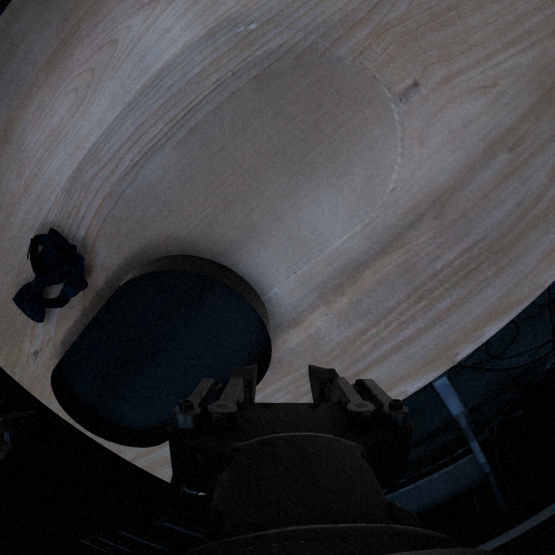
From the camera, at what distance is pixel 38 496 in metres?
0.815

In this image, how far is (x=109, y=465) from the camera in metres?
1.165

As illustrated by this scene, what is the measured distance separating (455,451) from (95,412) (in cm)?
188.1

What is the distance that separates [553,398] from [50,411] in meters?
2.317

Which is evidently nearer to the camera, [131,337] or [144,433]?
[131,337]

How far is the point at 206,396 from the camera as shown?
13.0cm

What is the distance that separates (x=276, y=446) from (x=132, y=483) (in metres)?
1.584

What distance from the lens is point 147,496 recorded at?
1236 millimetres

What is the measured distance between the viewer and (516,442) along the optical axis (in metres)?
1.282

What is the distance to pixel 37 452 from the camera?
93.2 cm

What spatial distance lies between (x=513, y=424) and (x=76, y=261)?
6.650 ft

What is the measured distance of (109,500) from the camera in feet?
3.438

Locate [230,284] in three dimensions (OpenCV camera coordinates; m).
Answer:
(-0.036, 0.006, 0.255)

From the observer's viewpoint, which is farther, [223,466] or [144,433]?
[144,433]

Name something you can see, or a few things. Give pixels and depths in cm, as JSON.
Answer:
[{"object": "dark blue bow tie", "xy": [59, 258], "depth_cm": 25.5}]

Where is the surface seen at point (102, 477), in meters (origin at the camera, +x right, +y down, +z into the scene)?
(-0.747, 0.864, 1.103)

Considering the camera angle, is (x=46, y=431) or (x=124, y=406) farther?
(x=46, y=431)

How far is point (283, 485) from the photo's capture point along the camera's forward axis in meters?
0.062
